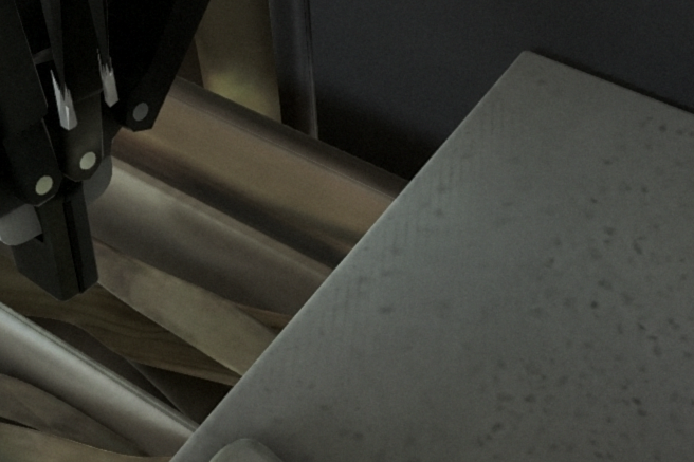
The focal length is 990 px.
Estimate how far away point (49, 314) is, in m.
0.474
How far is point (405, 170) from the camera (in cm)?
49.7
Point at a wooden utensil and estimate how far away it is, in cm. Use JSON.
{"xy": [204, 320], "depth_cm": 43.0}
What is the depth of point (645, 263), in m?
0.322
